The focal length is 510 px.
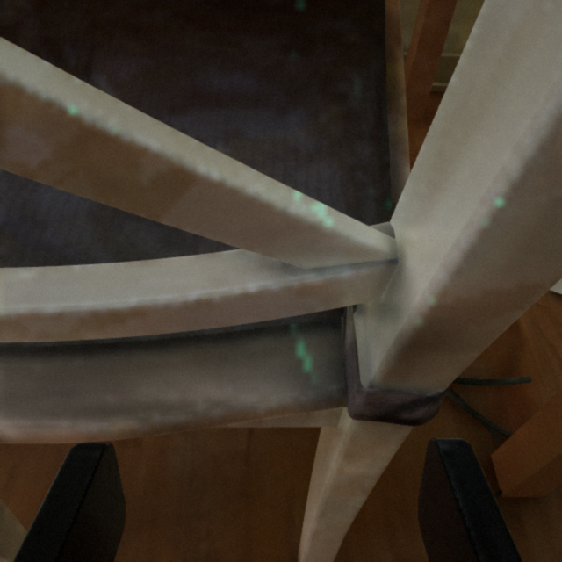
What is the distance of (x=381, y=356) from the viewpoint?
7.45 inches

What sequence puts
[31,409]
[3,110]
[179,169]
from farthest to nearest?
[31,409]
[179,169]
[3,110]

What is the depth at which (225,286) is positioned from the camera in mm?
162

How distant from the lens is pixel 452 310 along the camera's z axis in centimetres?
14.3

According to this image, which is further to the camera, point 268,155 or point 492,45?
point 268,155

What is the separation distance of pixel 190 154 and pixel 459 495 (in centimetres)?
7.9

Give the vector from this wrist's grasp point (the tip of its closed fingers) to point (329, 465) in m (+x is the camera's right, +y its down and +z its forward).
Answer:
(0.034, 0.085, 0.228)

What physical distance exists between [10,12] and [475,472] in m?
0.427

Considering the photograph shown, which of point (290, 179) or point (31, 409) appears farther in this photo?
point (290, 179)

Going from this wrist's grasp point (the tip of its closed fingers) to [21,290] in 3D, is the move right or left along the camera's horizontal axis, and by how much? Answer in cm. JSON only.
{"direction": "left", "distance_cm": 8.0}

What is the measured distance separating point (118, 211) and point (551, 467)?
1.742 ft

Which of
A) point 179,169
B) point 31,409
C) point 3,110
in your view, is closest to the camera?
point 3,110

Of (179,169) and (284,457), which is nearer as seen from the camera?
(179,169)

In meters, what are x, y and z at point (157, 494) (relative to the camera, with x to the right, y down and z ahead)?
(-0.154, 0.266, 0.629)

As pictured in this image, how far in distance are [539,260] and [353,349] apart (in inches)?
4.21

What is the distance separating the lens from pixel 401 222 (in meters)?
0.166

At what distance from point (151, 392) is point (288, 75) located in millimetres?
227

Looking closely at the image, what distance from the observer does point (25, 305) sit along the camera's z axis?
0.513 feet

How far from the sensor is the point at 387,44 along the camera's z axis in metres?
0.430

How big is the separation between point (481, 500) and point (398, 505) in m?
0.616

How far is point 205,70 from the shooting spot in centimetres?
34.0

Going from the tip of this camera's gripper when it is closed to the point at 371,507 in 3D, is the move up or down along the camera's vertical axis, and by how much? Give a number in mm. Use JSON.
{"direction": "down", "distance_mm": 246}

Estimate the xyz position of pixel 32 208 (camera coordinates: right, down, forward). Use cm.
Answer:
(-12.8, -3.7, 26.0)

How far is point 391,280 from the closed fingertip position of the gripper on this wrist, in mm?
94

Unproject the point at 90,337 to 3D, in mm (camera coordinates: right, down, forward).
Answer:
(-67, 20, 178)

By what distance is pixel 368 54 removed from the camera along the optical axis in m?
0.363

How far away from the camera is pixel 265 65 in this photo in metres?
0.344
